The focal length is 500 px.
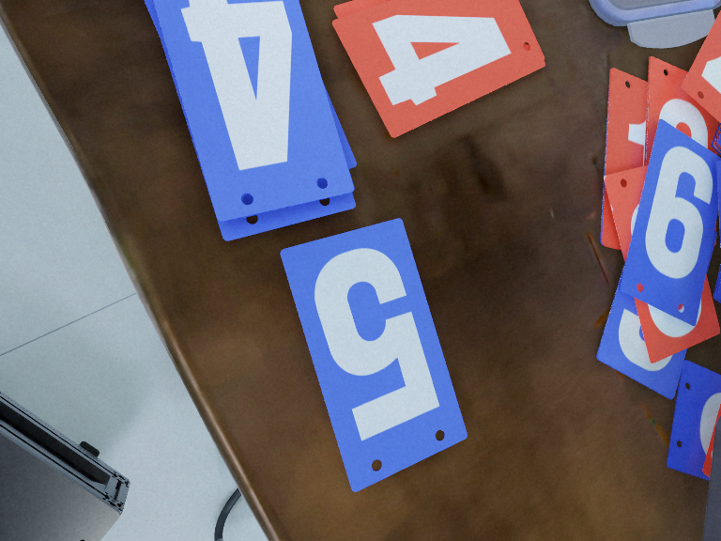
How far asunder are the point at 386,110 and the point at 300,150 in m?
0.065

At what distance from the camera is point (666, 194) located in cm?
37.3

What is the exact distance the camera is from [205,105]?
26.0cm

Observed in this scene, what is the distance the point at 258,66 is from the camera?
0.272 meters

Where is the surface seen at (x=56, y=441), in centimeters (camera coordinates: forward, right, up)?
(87.1, -53.3, -30.1)

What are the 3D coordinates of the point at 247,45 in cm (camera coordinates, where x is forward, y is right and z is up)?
(27.1, -6.2, 12.3)

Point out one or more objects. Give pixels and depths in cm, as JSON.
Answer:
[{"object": "blue card", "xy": [384, 394], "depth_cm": 28.6}, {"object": "red card", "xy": [406, 75], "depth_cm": 31.2}]

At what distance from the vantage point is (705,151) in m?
0.392

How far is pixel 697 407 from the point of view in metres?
0.372

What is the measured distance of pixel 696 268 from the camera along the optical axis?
379mm

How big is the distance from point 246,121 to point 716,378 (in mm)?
392

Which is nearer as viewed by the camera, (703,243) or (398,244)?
(398,244)

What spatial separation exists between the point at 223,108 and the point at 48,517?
77.0 cm

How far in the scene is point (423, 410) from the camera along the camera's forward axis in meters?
0.294

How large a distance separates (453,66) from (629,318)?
8.51 inches

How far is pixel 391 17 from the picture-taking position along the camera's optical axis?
1.025 ft

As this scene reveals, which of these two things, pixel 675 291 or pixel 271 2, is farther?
pixel 675 291

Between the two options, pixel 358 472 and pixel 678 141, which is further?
pixel 678 141
